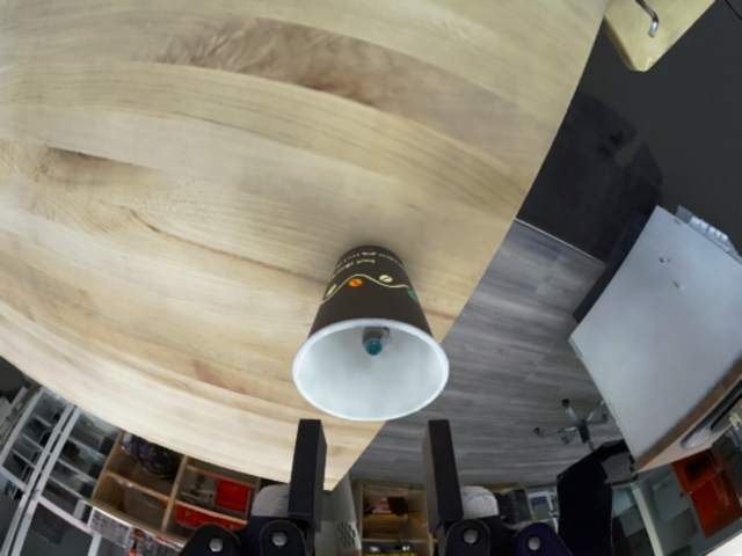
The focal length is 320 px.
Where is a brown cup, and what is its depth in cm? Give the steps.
Pixel: (318, 377)
Endpoints: (347, 419), (410, 281)
Size in pixels = sqrt((410 - 347)^2 + (419 - 281)^2) = 152 px
Physical size ≈ 10.1 cm
Depth = focal length * physical size / size in pixels = 320 * 10.1 / 152 = 21.3 cm
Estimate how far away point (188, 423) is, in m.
0.407
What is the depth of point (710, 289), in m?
0.669
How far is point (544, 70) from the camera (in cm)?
17.2
